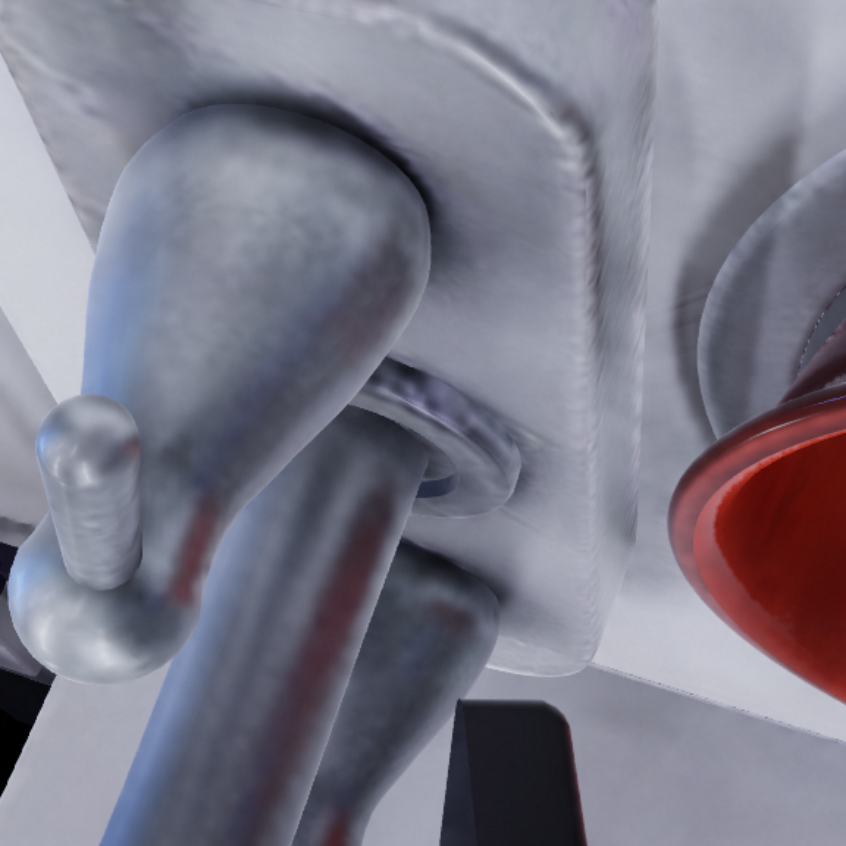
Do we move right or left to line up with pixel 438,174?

Right

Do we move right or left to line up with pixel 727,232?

Right

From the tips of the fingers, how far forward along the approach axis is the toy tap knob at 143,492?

1.3 in

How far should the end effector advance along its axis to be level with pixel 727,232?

2.9 in

